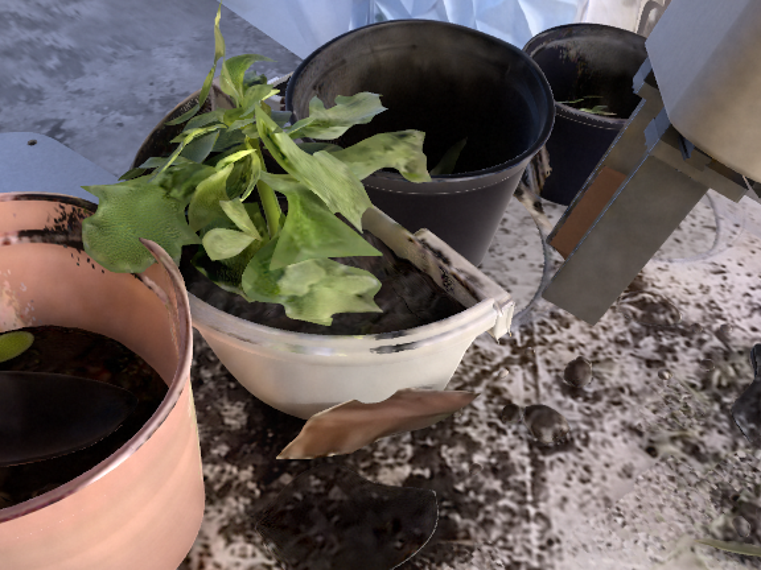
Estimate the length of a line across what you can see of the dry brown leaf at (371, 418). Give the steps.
Physical size: about 9.1 cm
Edges: (282, 449), (455, 390)
Apparent size = sqrt((455 - 282)^2 + (449 - 390)^2) = 183 px
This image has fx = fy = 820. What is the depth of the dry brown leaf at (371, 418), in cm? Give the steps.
Distance = focal length * physical size / apparent size = 820 * 9.1 / 183 = 40.8 cm
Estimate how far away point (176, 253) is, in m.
0.328
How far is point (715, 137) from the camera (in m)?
0.265
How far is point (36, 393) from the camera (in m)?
0.338
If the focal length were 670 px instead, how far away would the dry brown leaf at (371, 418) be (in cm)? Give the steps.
Distance = focal length * physical size / apparent size = 670 * 9.1 / 183 = 33.3 cm
